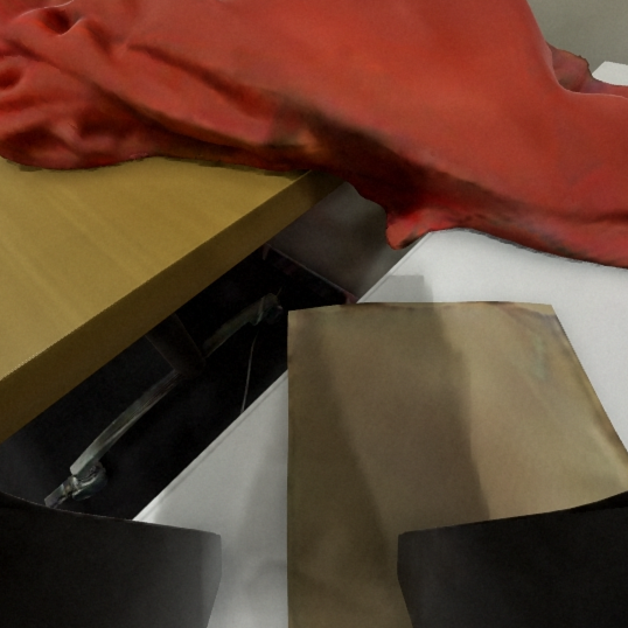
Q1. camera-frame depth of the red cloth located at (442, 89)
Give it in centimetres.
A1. 13.6 centimetres, roughly.

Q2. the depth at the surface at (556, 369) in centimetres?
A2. Roughly 11.8 centimetres from the viewpoint.

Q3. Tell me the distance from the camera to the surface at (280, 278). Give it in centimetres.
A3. Close to 110.6 centimetres.

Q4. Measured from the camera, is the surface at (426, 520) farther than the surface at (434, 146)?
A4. No

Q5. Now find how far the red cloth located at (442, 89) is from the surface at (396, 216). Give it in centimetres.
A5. Around 6.3 centimetres.

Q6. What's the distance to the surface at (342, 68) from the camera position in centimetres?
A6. The surface at (342, 68) sits about 14.3 centimetres away.

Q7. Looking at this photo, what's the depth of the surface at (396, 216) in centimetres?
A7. I'd estimate 18.2 centimetres.

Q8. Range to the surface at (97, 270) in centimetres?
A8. The camera is 14.9 centimetres from the surface at (97, 270).

